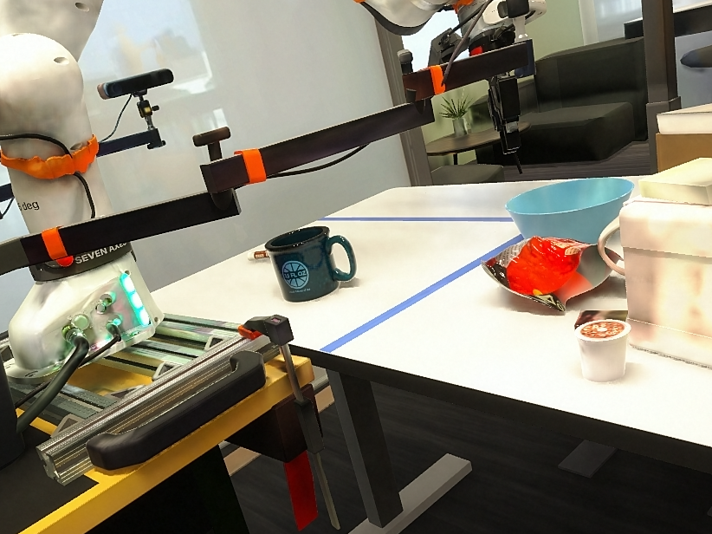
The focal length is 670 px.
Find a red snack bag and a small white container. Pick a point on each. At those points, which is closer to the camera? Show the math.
Red snack bag: pixel (567, 267), depth ≈ 72.8 cm
Small white container: pixel (596, 355), depth ≈ 58.9 cm
Compare the depths: 58.9 < 72.8
Closer: small white container
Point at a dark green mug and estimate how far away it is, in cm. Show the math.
Position in the image: (309, 252)
Edges: (275, 275), (352, 247)
Span in pixels = √((352 − 275)² + (275 − 247)²) = 82 px
Actual span ≈ 12.6 cm
Depth = focal length × actual span / span in pixels = 670 × 12.6 / 82 = 103.0 cm
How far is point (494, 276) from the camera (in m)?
0.787
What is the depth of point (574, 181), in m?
1.030
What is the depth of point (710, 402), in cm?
53.5
